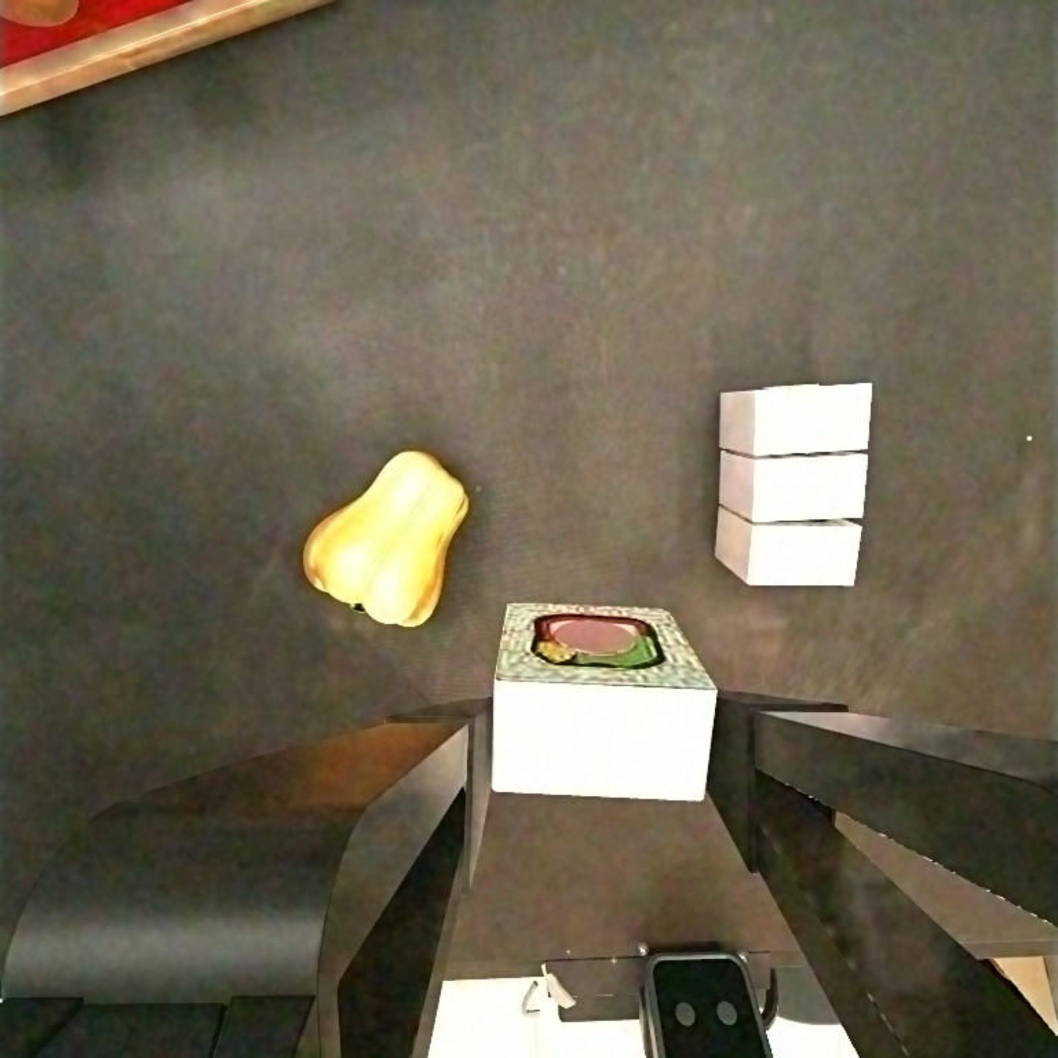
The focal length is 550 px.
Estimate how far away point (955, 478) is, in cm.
21.6
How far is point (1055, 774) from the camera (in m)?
0.045
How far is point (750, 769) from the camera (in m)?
0.086
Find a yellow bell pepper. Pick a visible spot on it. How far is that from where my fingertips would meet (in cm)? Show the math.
Where the fingertips would meet: at (588, 705), depth ~ 11.4 cm
Yellow bell pepper: at (407, 536), depth ~ 18.5 cm
Forward = object depth - fingertip depth = 18.5 - 11.4 = 7.1 cm
Right of the fingertips ~ -5.4 cm
Down from the fingertips ~ -3.4 cm
Distance = sqrt(forward**2 + right**2 + down**2) = sqrt(7.1**2 + (-5.4)**2 + (-3.4)**2) = 9.5 cm
